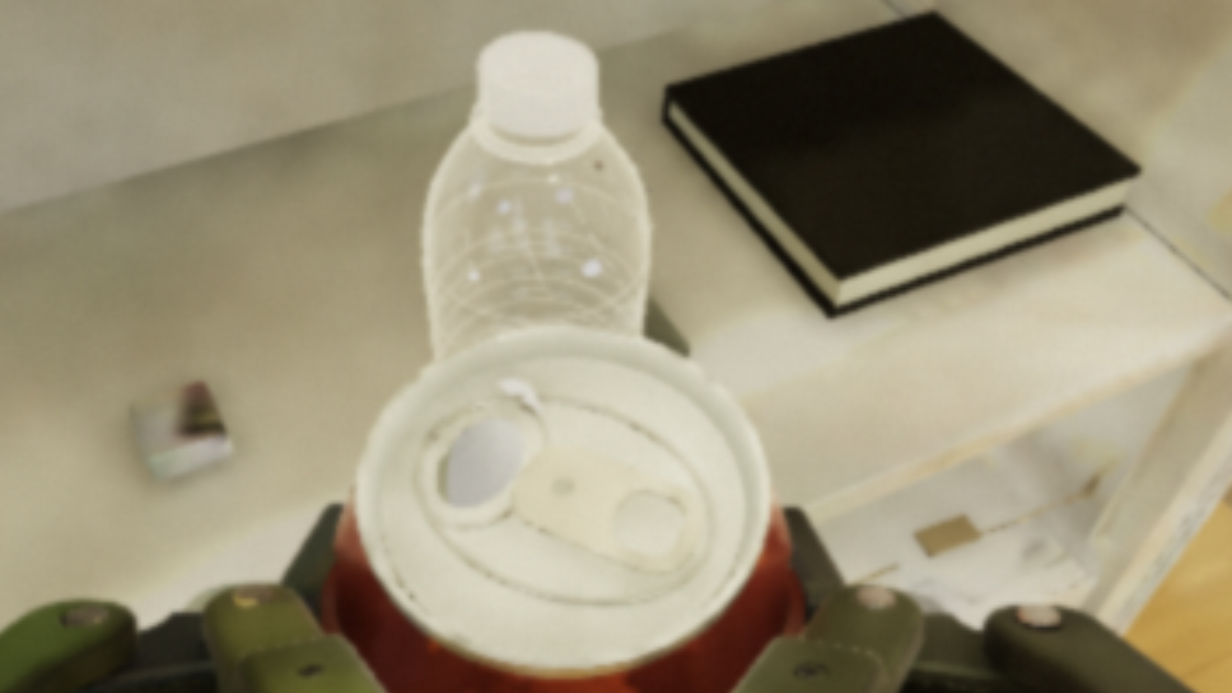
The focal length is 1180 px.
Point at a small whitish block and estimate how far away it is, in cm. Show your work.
Location: (187, 411)
Edges: (140, 445), (219, 418)
Span in the image = sqrt((219 - 140)**2 + (445 - 418)**2) = 83 px
Physical span ~ 2.9 cm
Depth = focal length * physical span / span in the image = 1180 * 2.9 / 83 = 41.2 cm
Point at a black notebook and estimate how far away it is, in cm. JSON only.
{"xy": [971, 169], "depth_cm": 52.0}
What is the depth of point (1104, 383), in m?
0.476
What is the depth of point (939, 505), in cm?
65.5
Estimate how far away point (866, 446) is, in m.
0.449
